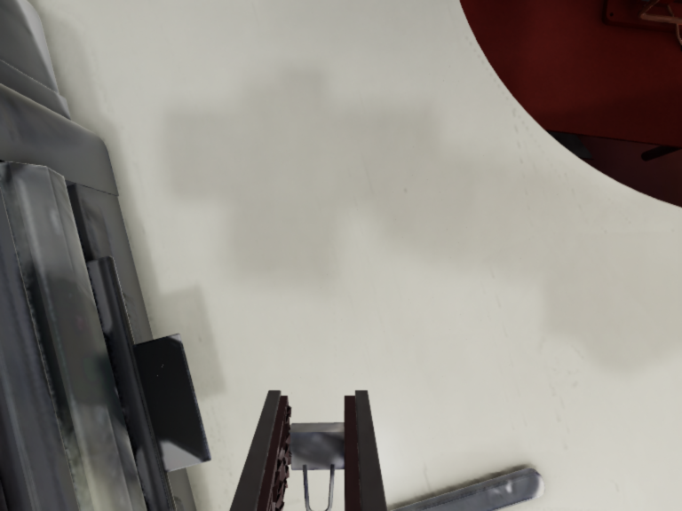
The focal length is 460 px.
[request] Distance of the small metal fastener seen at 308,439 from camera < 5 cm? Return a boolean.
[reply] False
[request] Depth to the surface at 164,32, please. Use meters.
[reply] 0.330 m
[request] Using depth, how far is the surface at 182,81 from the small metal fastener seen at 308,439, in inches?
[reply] 11.3 in
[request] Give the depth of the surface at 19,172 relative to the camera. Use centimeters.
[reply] 21.8 cm
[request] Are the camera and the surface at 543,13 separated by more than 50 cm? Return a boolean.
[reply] True
